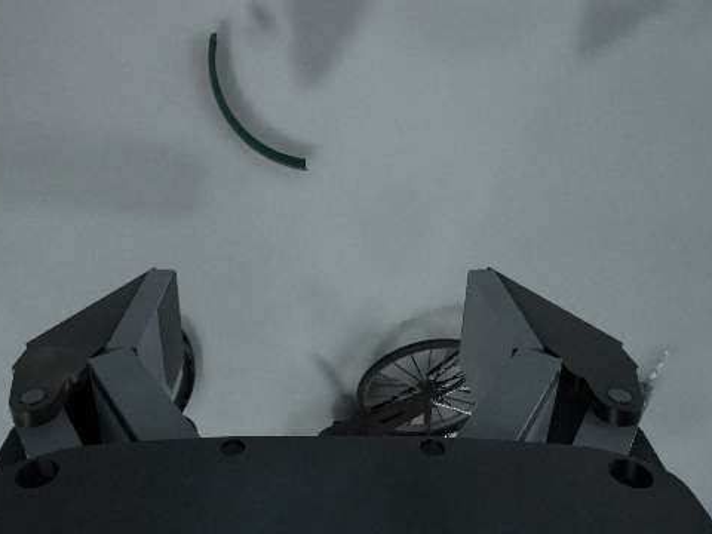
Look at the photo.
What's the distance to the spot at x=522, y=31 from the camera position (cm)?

approx. 20.4 centimetres

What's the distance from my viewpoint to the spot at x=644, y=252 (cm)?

approx. 27.6 centimetres

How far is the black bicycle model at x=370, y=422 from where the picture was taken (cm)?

approx. 28.7 centimetres

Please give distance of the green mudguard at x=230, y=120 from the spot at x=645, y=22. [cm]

approx. 14.0 centimetres

